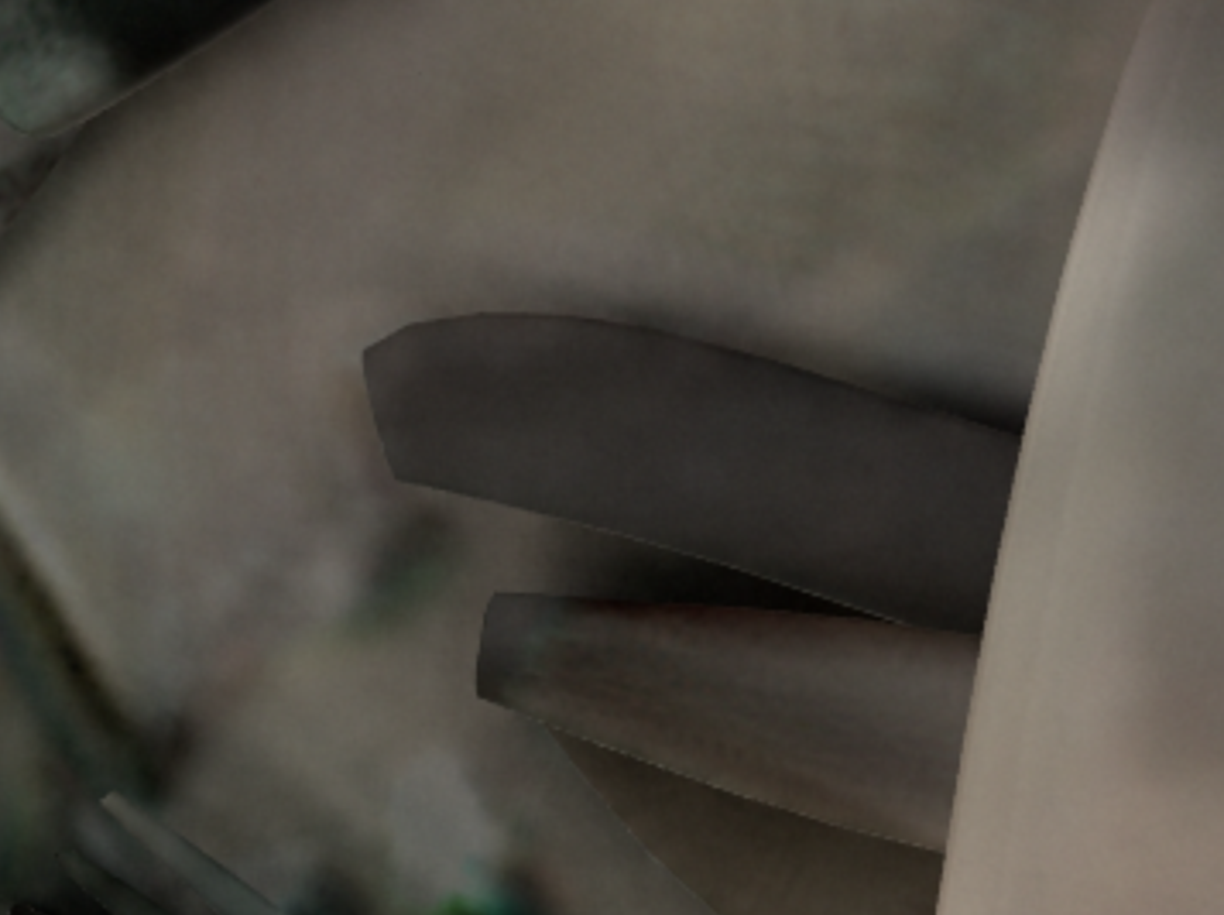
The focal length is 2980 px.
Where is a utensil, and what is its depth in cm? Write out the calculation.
Position in the image: (852, 738)
Edge pixels: (706, 784), (736, 606)
Size in the image = sqrt((736 - 706)^2 + (784 - 606)^2) = 181 px
True size: about 1.3 cm
Distance from the camera = focal length * true size / size in the image = 2980 * 1.3 / 181 = 21.4 cm
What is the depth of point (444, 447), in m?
0.224
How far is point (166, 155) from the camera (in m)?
0.231
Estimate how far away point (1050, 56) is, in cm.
20.9
